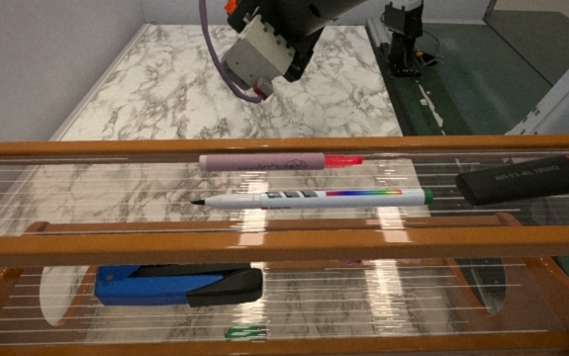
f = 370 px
* **the white pen at pixel (297,197) distance to camera:** 21 cm
* **the pink pen at pixel (326,160) distance to camera:** 23 cm
* **the black marker at pixel (478,189) distance to camera:** 21 cm
* **the point at (256,283) distance to camera:** 29 cm
* **the point at (20,136) distance to camera:** 66 cm
* **the point at (308,23) distance to camera:** 40 cm
* **estimated depth of the point at (397,62):** 98 cm
